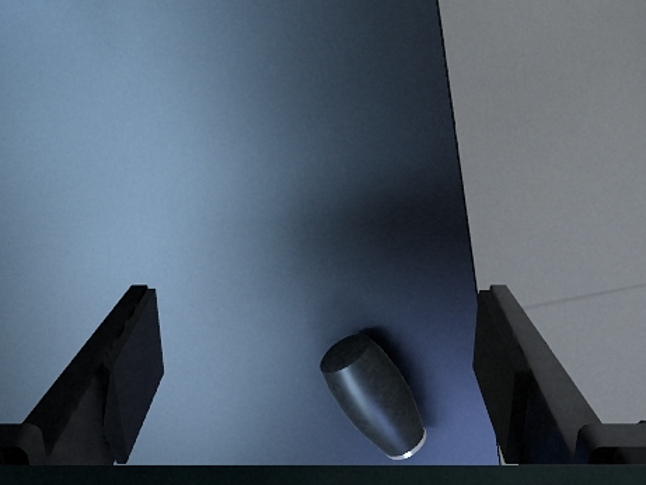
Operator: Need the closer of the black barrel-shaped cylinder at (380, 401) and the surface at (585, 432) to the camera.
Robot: The surface at (585, 432)
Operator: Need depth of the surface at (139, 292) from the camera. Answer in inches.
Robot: 7.1 in
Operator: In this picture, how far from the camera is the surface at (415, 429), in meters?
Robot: 0.278 m
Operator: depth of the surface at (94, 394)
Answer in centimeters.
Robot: 14.4 cm
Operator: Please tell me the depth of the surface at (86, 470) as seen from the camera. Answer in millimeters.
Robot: 101 mm
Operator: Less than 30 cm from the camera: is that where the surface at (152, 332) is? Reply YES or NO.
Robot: YES
